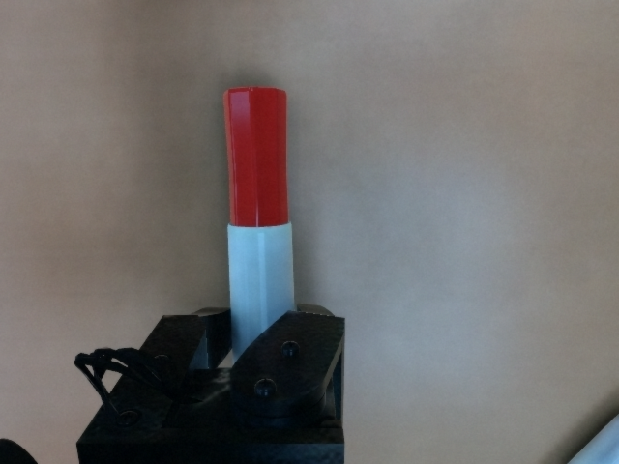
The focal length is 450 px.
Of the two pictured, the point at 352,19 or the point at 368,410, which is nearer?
the point at 352,19

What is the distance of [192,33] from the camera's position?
13.2cm

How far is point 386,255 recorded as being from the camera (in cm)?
14.2

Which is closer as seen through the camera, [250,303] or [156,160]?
[250,303]

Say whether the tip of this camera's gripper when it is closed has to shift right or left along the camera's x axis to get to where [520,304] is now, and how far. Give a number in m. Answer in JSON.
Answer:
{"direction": "right", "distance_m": 0.074}

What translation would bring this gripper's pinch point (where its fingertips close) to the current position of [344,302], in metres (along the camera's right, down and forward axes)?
(0.018, -0.002, 0.012)

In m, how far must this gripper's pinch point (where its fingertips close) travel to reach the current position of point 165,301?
0.04

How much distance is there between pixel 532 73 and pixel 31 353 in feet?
0.60

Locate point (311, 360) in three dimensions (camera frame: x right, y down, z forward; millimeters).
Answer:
(0, 22, 77)

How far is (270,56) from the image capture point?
0.435ft

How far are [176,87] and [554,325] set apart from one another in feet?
0.46

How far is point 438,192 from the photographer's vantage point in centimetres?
13.8

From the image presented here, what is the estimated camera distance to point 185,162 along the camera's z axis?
5.45 inches

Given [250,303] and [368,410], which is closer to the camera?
[250,303]

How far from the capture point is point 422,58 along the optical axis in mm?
132

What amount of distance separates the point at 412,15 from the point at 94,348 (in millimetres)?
145

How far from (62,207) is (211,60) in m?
0.07

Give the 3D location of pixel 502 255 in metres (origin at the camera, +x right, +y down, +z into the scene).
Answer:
(0.061, 0.007, 0.141)

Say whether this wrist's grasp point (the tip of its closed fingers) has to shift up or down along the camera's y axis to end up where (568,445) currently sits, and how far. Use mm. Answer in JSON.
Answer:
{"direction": "down", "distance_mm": 47}

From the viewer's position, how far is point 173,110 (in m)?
0.14

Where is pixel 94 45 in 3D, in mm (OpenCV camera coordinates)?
(-64, -55, 133)

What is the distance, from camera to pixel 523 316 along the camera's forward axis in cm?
14.5

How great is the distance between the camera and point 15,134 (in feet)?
0.45

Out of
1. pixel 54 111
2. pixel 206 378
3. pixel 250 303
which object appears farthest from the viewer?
pixel 54 111

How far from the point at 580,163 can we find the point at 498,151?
0.083 ft

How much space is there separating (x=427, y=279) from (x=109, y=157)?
106 mm

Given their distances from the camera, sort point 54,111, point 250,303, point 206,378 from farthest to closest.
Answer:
1. point 54,111
2. point 250,303
3. point 206,378
